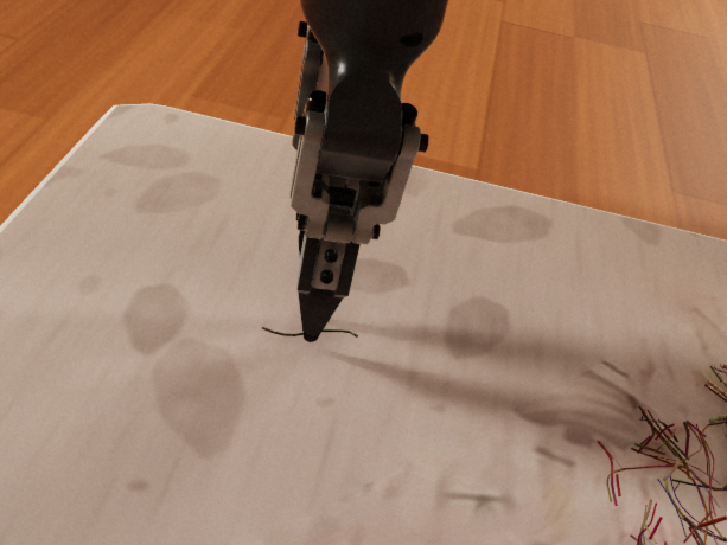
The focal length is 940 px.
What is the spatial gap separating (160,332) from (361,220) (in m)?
0.109

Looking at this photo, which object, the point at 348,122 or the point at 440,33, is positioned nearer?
the point at 348,122

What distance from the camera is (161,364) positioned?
37.0 centimetres

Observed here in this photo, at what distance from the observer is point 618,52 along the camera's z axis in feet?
5.235

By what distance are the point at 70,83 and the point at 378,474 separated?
0.963m

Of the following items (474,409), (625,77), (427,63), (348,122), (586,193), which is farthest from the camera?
(625,77)

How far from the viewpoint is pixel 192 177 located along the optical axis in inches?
19.03

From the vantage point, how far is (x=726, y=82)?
157.2cm

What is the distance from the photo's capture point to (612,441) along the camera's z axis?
38.1 centimetres

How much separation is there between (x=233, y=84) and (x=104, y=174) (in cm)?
80.6

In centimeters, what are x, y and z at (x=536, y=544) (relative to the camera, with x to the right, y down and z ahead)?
(6.1, 9.6, 33.2)

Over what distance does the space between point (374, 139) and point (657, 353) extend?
8.18 inches

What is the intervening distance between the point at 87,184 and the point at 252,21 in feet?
3.367

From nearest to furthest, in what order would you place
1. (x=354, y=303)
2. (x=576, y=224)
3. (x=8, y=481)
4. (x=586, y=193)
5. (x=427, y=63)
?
(x=8, y=481) → (x=354, y=303) → (x=576, y=224) → (x=586, y=193) → (x=427, y=63)

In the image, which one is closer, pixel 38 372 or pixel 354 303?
pixel 38 372

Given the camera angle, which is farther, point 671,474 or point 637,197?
point 637,197

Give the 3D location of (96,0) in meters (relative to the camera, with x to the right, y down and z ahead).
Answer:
(-0.398, -0.406, 1.392)

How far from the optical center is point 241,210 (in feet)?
1.532

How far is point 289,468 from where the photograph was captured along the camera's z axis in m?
0.339

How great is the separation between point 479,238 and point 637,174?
0.827 metres

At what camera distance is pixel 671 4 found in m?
1.862

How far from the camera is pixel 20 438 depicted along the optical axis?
328 millimetres

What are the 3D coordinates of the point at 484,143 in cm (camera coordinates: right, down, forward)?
(16.0, -17.0, 124.0)
